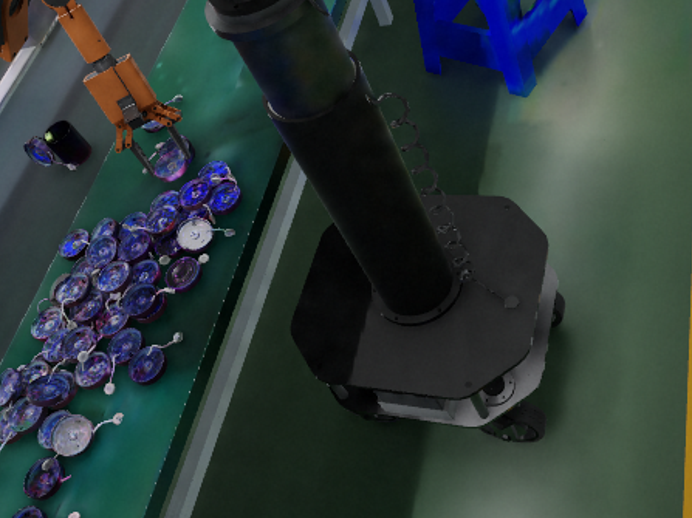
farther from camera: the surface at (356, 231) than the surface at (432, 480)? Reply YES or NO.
NO.
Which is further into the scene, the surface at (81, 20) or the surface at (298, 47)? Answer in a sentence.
When the surface at (81, 20) and the surface at (298, 47) are compared by camera distance, the farther is the surface at (81, 20).
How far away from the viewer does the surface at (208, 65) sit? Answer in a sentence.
The surface at (208, 65) is at a depth of 1.58 m.
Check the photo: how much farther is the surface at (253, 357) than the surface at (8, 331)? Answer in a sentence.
Relative to the surface at (8, 331), the surface at (253, 357) is further back by 0.78 m.
